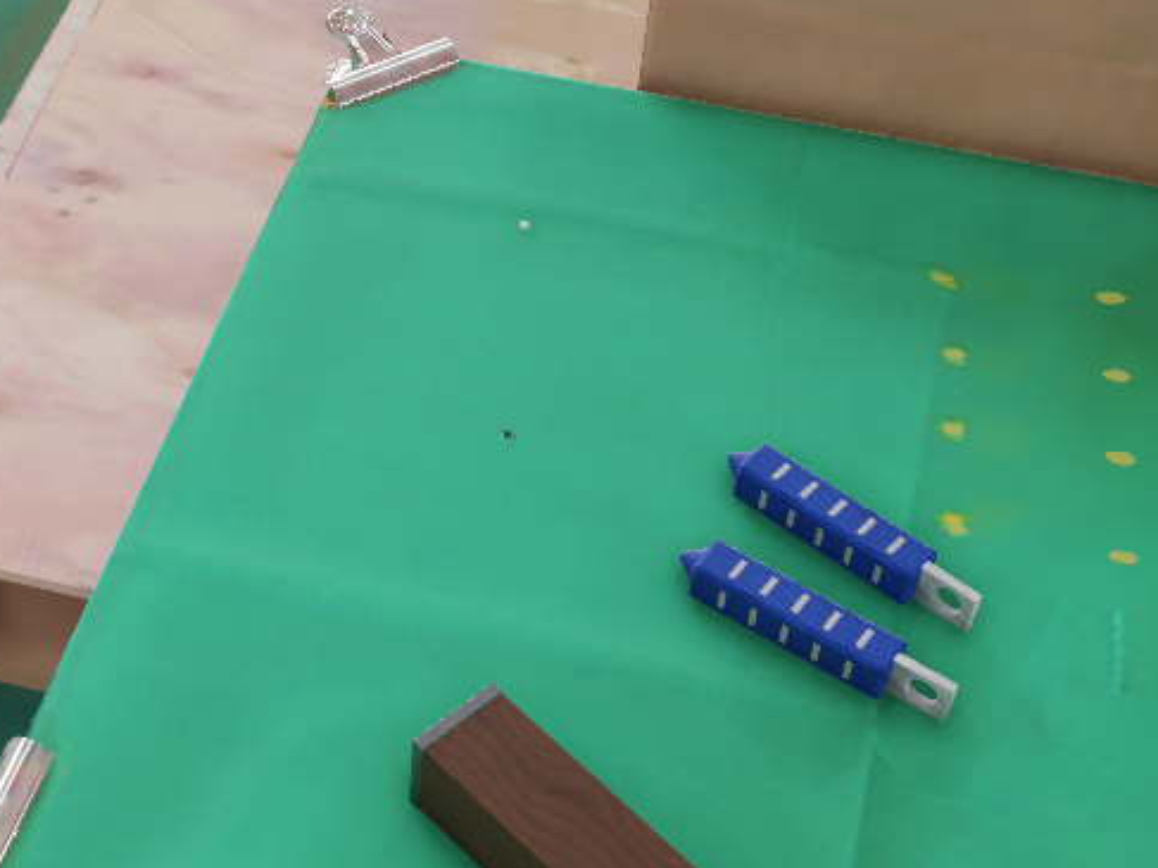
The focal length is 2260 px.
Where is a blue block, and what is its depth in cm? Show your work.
Location: (764, 476)
Endpoints: (728, 454), (974, 615)
Span in the image = sqrt((974 - 728)**2 + (615 - 454)**2) = 294 px
True span ~ 12.7 cm
Distance = focal length * true span / span in the image = 2260 * 12.7 / 294 = 97.6 cm
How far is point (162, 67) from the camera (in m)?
2.008
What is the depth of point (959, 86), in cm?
113.7
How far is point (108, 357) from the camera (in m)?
1.780
